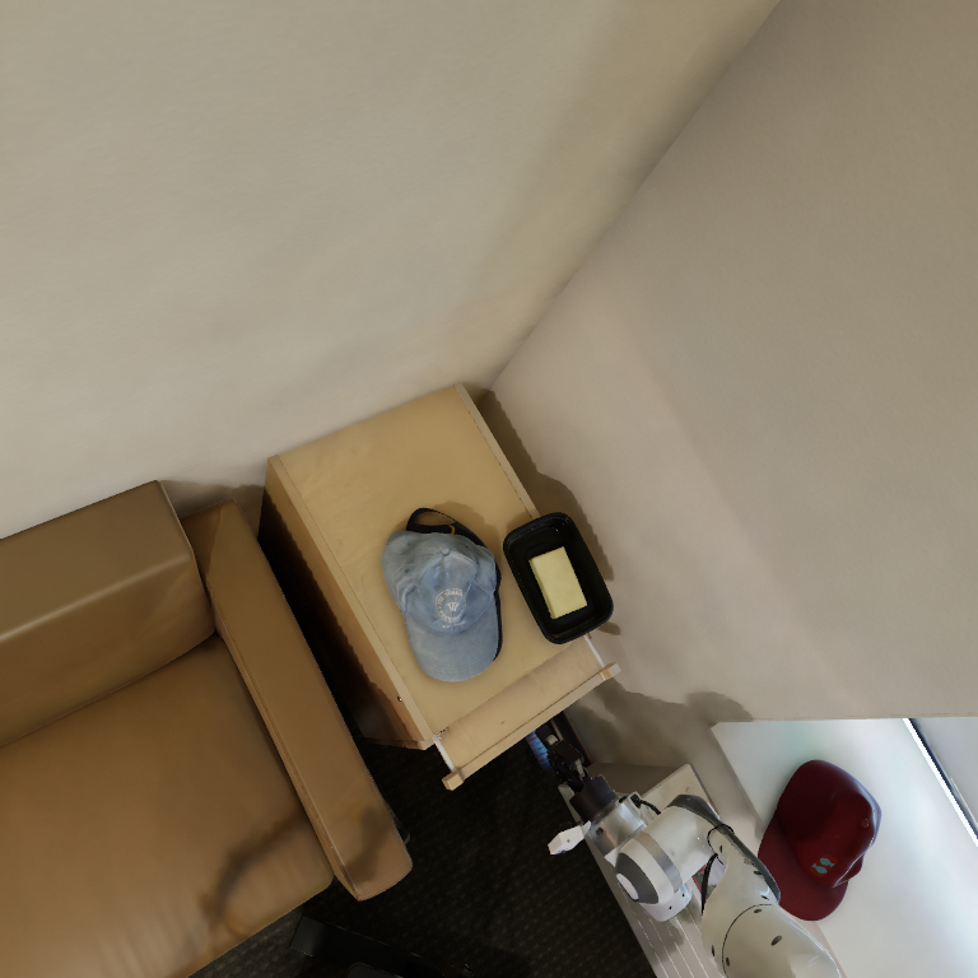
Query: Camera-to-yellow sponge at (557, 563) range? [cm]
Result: About 144 cm.
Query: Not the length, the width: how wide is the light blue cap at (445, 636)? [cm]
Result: About 17 cm.
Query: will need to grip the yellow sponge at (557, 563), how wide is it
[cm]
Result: About 7 cm.
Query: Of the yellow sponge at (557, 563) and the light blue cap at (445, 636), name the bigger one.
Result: The light blue cap.
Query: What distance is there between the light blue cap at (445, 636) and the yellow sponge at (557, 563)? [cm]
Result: About 26 cm.
